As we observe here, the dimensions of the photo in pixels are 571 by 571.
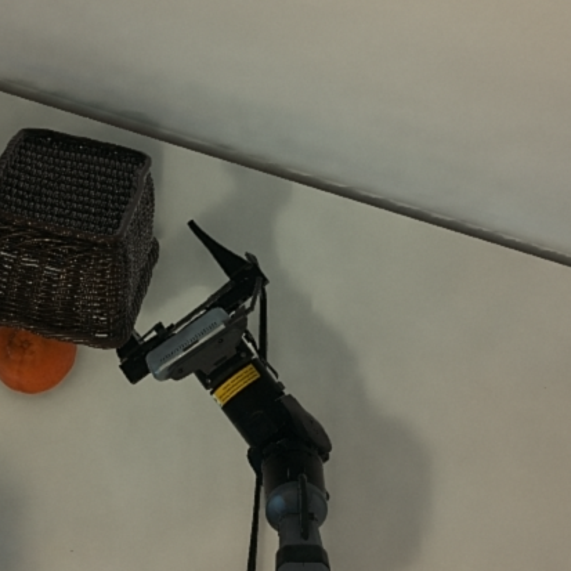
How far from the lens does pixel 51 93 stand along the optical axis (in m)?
2.633

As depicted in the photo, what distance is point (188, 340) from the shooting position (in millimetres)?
2340

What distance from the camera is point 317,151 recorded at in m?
2.526

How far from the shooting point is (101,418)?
8.506 feet

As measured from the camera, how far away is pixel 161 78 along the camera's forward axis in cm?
241.4

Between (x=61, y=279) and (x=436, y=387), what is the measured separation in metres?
0.469

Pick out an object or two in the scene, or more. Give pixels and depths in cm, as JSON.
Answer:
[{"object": "dark brown woven basket", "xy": [108, 217], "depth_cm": 239.5}]

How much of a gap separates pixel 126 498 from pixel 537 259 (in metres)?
0.487

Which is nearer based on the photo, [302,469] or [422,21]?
[422,21]

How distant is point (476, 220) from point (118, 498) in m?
0.461

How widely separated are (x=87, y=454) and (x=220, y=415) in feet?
0.459

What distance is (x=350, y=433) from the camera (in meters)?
2.606

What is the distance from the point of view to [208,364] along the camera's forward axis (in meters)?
2.370

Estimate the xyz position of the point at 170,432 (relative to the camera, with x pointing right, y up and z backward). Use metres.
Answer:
(-0.116, -0.148, -2.595)

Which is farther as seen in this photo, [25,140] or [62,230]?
[25,140]

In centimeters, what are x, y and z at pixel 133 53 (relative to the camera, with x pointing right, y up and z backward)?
(-13.9, 21.3, -234.8)

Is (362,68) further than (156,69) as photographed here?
No

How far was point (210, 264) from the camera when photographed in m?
2.622
